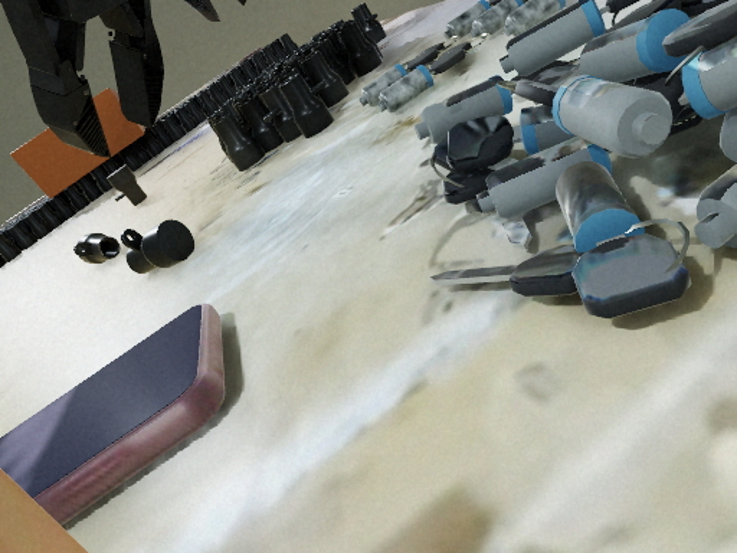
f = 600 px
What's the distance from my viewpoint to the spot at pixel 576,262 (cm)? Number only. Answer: 13.0
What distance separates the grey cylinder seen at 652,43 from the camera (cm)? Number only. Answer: 14.8
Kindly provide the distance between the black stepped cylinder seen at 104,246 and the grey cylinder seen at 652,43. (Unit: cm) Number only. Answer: 46.6
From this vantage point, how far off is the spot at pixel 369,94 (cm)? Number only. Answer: 39.9
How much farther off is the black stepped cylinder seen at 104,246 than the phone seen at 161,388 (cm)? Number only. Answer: 31.8
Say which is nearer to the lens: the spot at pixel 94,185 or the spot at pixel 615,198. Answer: spot at pixel 615,198
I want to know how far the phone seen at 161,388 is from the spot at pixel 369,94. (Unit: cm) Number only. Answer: 26.9
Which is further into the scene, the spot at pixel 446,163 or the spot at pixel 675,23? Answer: spot at pixel 446,163
